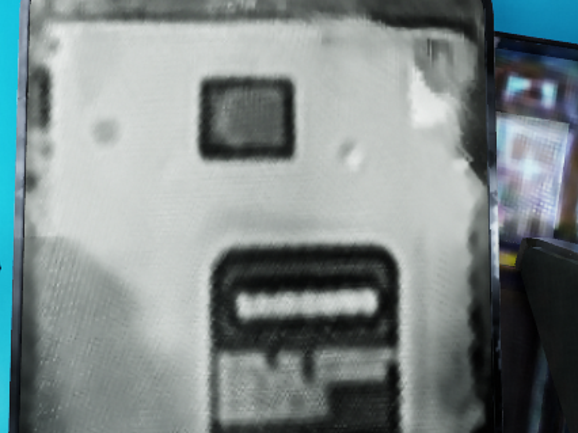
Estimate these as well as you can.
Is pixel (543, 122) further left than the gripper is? no
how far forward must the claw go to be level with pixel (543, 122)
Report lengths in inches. 0.7
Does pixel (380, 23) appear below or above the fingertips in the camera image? above
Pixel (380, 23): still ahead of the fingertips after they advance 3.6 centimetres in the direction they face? no
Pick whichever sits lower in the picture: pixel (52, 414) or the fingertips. pixel (52, 414)
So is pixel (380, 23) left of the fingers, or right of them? right
